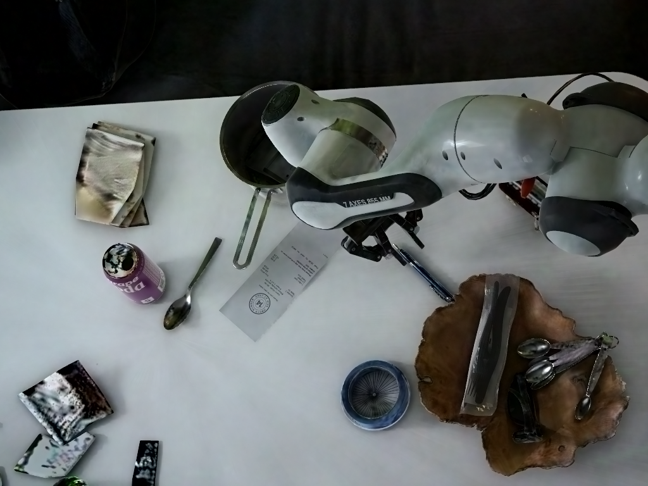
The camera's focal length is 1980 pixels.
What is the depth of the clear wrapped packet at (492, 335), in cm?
286.3
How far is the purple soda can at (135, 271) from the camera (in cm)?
286.0
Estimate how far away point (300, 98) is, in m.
2.66
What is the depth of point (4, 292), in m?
3.09
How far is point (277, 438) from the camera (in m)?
2.90
